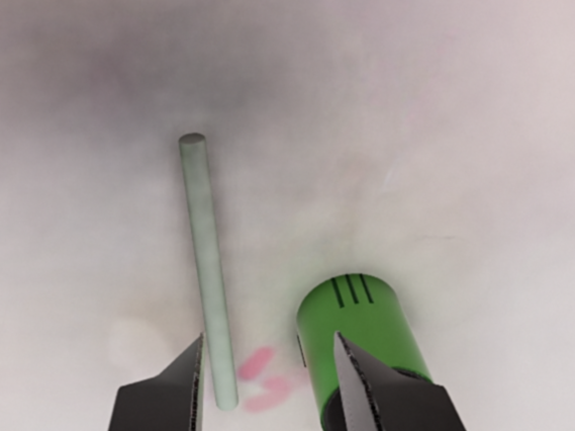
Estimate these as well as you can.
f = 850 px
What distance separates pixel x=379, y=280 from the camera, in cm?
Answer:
About 28.2cm from the camera.
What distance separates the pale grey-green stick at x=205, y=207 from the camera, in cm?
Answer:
About 25.1cm from the camera.
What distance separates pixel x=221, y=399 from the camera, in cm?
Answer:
About 29.2cm from the camera.
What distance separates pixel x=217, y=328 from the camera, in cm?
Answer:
About 27.5cm from the camera.
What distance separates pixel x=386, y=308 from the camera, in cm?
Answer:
About 26.9cm from the camera.
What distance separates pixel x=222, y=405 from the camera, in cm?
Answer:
About 29.3cm from the camera.
